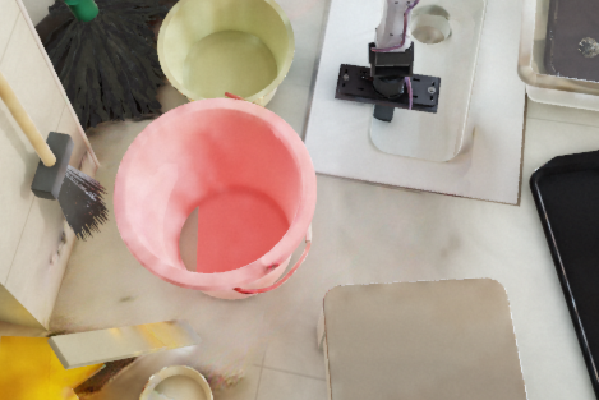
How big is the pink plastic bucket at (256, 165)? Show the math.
Physical span ≈ 35.2 cm
Opposite edges: (120, 165), (311, 220)
Span in pixels = √((311 − 120)² + (220 − 165)²) = 199 px
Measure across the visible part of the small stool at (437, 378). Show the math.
Physical span ≈ 30.4 cm
Opposite edges: (327, 385), (523, 374)
Span in pixels = √((523 − 327)² + (385 − 374)²) = 196 px
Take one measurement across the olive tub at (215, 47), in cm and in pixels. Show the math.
Physical span ≈ 28.4 cm
Opposite edges: (158, 38), (294, 48)
Span in pixels = √((294 − 158)² + (48 − 38)²) = 136 px
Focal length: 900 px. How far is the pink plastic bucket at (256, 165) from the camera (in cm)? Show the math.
Depth = focal length × physical span ÷ span in pixels = 900 × 35.2 ÷ 199 = 159.2 cm
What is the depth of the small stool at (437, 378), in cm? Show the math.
Depth = focal length × physical span ÷ span in pixels = 900 × 30.4 ÷ 196 = 139.6 cm
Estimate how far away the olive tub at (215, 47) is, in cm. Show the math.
Depth = focal length × physical span ÷ span in pixels = 900 × 28.4 ÷ 136 = 187.9 cm
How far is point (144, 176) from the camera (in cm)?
163.6
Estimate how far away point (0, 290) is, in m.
1.52
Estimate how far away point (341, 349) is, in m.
1.45
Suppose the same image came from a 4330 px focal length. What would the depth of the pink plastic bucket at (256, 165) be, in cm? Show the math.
Depth = focal length × physical span ÷ span in pixels = 4330 × 35.2 ÷ 199 = 765.9 cm
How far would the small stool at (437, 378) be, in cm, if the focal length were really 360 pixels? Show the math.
Depth = focal length × physical span ÷ span in pixels = 360 × 30.4 ÷ 196 = 55.8 cm
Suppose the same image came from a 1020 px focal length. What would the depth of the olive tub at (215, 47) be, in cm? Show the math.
Depth = focal length × physical span ÷ span in pixels = 1020 × 28.4 ÷ 136 = 213.0 cm
